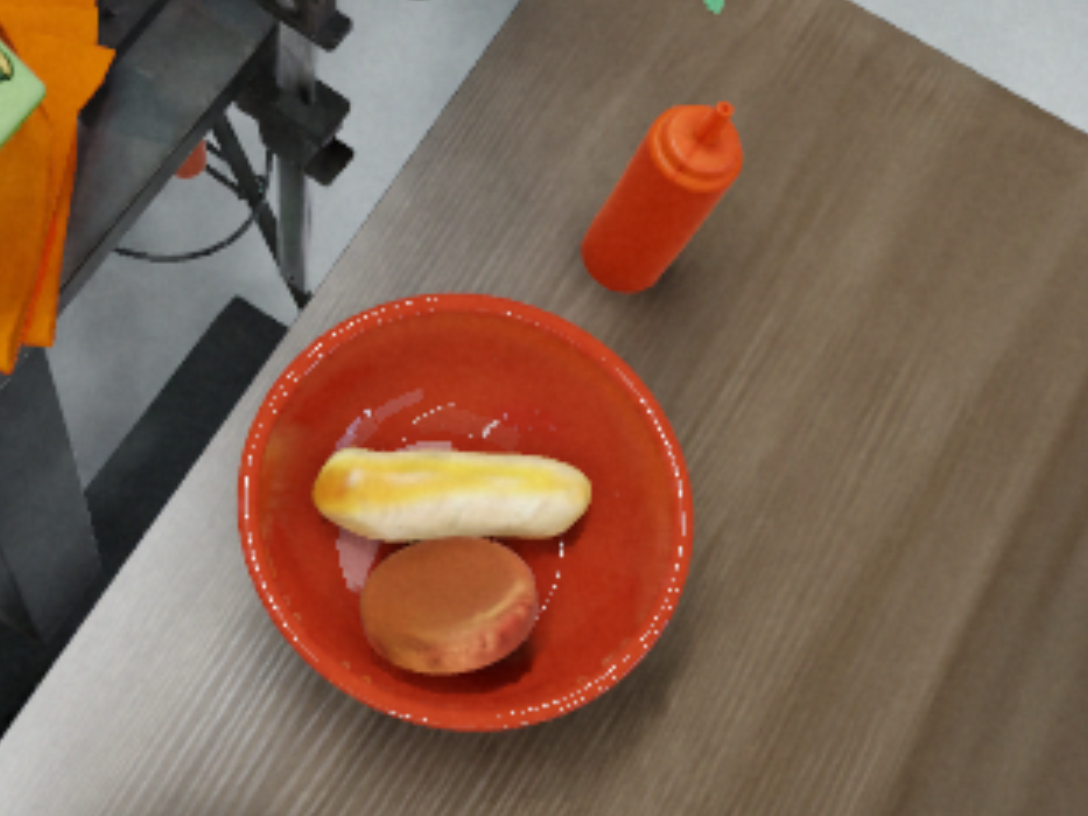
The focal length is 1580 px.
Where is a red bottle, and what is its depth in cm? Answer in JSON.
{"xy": [683, 148], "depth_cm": 55.3}
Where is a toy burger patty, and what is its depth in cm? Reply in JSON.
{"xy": [432, 611], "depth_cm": 54.4}
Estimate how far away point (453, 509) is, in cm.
57.2
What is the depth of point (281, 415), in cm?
55.4
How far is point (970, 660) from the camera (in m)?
0.604
